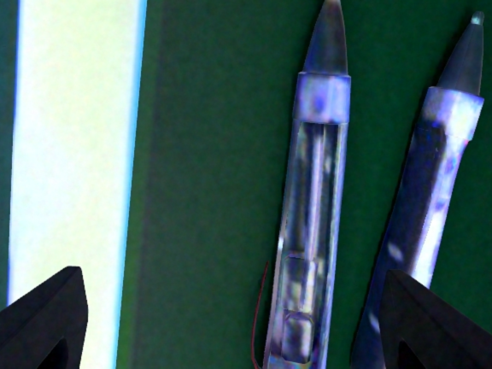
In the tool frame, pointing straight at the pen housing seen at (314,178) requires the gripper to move down.
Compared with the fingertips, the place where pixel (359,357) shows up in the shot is lower.
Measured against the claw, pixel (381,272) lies right.
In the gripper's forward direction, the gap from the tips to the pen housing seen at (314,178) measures 101mm.
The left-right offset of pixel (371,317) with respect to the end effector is 59mm to the right.
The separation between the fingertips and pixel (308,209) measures 118mm.
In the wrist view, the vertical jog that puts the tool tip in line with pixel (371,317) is 98mm down.
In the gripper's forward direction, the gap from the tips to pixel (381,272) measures 98mm.
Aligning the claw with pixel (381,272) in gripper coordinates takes 63mm to the right and 79mm down.
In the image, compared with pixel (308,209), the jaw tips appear lower.
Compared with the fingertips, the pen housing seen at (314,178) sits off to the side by 31mm to the right.
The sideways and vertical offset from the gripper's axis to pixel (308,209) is 30mm to the right and 49mm down.
